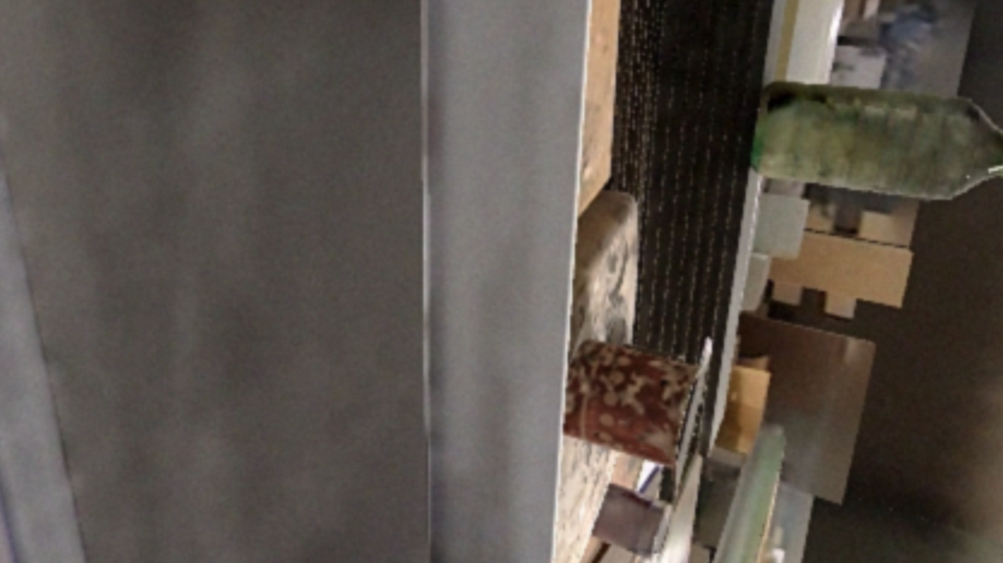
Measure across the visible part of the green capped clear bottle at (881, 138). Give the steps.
True size ~ 7.8 cm
Endpoints: (875, 192), (887, 90)
Size in pixels = sqrt((887 - 875)**2 + (192 - 90)**2) = 103 px
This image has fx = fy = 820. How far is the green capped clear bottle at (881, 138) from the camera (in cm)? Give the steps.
Depth = focal length * true size / size in pixels = 820 * 7.8 / 103 = 62.1 cm
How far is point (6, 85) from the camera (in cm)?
8.6
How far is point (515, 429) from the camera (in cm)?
8.4
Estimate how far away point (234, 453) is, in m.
0.135
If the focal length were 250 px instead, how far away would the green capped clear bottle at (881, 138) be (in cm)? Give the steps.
Depth = focal length * true size / size in pixels = 250 * 7.8 / 103 = 18.9 cm
